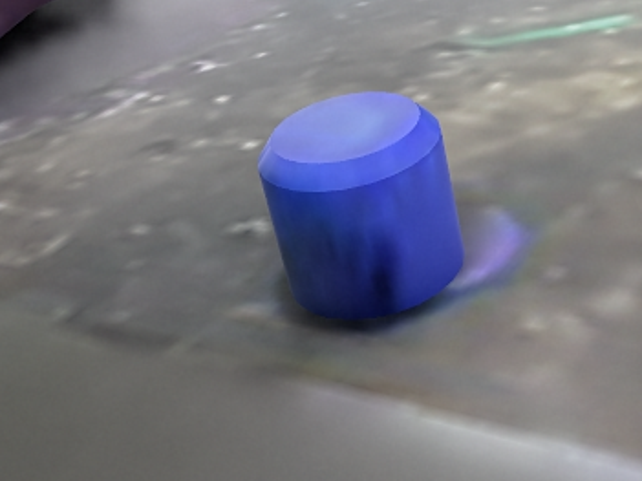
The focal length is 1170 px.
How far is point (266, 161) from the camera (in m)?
0.166
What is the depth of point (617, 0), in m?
0.262
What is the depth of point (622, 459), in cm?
13.3
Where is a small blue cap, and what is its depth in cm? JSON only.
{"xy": [377, 174], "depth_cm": 15.8}
